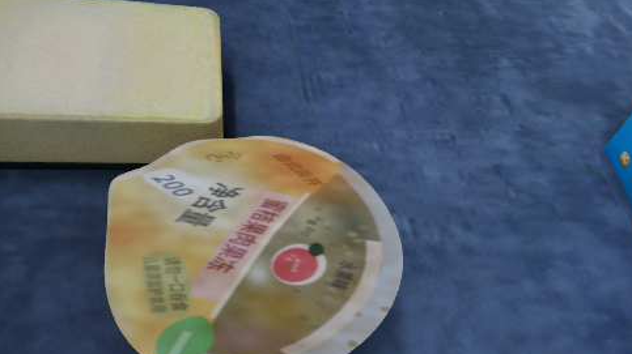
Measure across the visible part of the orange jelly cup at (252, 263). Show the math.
Real size ≈ 9.7 cm
Edges: (104, 263), (402, 263)
Size in pixels = 402 - 104 = 298 px
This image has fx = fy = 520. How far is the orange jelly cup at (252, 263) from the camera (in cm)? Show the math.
Depth = focal length * real size / size in pixels = 520 * 9.7 / 298 = 16.9 cm
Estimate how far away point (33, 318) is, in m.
0.18
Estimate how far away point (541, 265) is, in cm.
25.5
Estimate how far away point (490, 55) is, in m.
0.34
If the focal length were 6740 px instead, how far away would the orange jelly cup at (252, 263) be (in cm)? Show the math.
Depth = focal length * real size / size in pixels = 6740 * 9.7 / 298 = 219.4 cm
